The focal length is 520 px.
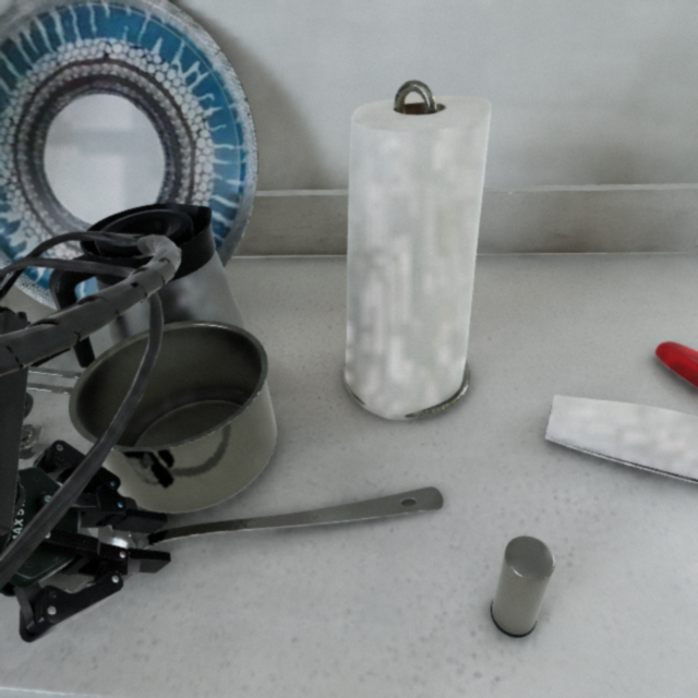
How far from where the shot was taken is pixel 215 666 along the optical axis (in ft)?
1.220

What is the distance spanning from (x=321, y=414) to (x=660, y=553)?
0.329 meters

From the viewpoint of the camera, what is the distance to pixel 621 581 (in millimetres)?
403

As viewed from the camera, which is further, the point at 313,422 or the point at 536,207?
the point at 536,207

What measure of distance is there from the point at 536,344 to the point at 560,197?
0.251 metres

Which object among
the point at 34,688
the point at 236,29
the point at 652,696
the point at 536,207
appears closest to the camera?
the point at 652,696

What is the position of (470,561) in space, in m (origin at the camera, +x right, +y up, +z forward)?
(0.099, -0.173, 0.423)

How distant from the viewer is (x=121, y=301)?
0.491 ft

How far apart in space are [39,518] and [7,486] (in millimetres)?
152

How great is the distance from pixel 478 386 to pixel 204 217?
0.365 m

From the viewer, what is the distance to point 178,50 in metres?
0.667

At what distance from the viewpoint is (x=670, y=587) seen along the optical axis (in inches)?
15.65

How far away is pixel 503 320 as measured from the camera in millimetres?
679

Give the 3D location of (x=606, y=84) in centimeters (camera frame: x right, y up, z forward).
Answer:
(33.5, 34.3, 67.5)

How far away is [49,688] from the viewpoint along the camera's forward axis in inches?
14.45

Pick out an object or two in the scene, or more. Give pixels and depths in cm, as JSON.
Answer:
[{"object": "white paper towel roll", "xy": [411, 189], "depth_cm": 40.7}, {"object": "steel paper towel holder", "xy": [413, 86], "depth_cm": 41.2}, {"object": "metallic cylinder", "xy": [532, 580], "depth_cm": 32.6}, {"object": "red-handled utensil", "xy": [681, 364], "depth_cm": 56.2}, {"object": "steel pasta server", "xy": [361, 513], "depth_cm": 45.4}]

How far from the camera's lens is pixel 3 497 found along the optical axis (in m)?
0.248
